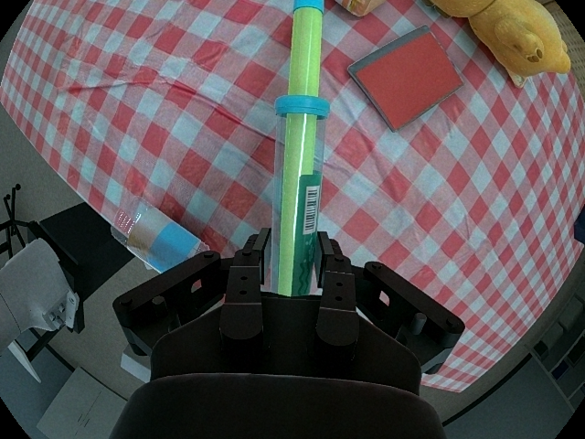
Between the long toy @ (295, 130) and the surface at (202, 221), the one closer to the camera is the long toy @ (295, 130).
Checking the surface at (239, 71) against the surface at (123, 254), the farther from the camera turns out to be the surface at (123, 254).
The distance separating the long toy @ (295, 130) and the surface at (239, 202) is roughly fifteen centimetres.
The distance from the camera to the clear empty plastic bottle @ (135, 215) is twenty-one centimetres.
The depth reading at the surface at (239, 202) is twenty-five centimetres.
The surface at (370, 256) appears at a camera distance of twenty-seven centimetres.
